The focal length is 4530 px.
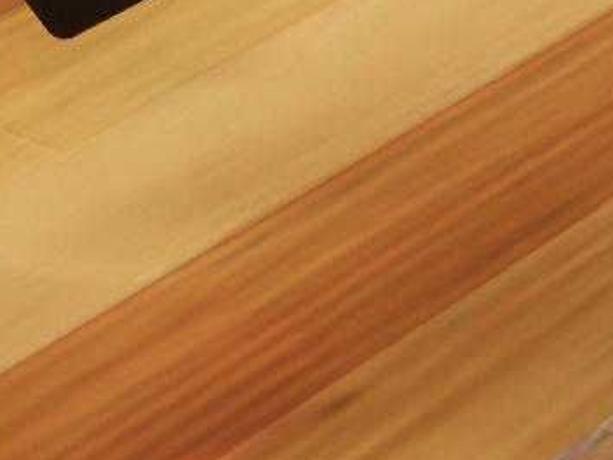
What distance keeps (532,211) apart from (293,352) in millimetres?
49

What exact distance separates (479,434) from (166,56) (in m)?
0.103

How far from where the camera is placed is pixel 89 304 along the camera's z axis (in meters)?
0.538

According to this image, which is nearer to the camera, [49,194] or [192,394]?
[192,394]

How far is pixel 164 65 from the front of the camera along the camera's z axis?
59.7 centimetres

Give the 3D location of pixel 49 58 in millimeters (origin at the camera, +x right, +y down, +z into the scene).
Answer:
(-34, -23, 597)

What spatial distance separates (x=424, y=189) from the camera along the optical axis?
570mm

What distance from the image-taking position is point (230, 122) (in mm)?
583

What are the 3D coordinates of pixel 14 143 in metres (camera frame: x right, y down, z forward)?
(-0.037, -0.011, 0.575)

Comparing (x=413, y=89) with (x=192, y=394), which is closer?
(x=192, y=394)

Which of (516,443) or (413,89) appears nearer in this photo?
(516,443)

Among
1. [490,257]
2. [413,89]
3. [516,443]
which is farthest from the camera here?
[413,89]

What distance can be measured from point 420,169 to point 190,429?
73 mm

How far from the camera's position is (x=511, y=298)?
54.5 cm

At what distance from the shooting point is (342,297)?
0.543m

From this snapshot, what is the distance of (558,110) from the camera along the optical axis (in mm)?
591

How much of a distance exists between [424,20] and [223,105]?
39 mm

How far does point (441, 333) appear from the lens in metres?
0.537

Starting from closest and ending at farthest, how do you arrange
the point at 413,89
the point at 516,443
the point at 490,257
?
the point at 516,443
the point at 490,257
the point at 413,89

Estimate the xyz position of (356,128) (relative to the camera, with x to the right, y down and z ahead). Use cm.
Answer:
(0.6, -1.3, 58.4)

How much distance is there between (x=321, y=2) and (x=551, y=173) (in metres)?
0.056

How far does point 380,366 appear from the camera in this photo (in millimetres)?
529
